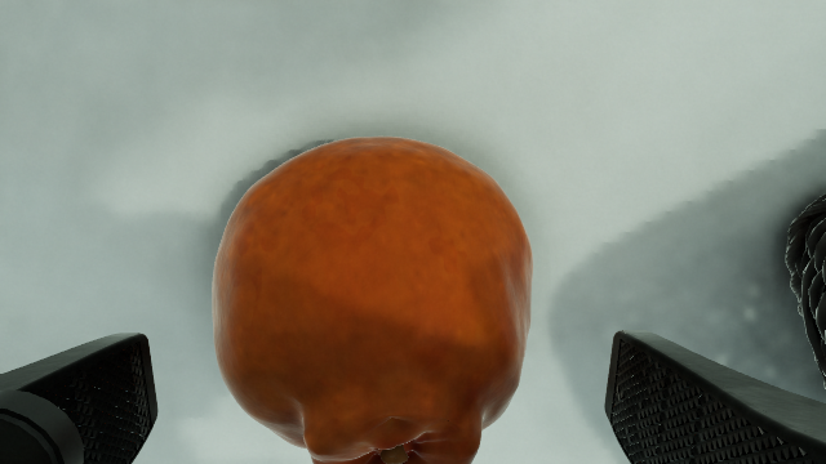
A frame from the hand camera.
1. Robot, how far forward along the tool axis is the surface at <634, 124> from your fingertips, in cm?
About 5 centimetres.
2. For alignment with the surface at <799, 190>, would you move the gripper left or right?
Right.
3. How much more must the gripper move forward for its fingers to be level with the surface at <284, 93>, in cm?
About 4 centimetres.
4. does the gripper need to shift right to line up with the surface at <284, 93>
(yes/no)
No.
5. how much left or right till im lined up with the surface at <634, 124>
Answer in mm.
68 millimetres right.
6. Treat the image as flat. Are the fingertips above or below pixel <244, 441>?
Above.
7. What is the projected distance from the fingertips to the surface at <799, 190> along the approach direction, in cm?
About 6 centimetres.
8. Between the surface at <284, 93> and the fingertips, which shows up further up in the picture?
The surface at <284, 93>.
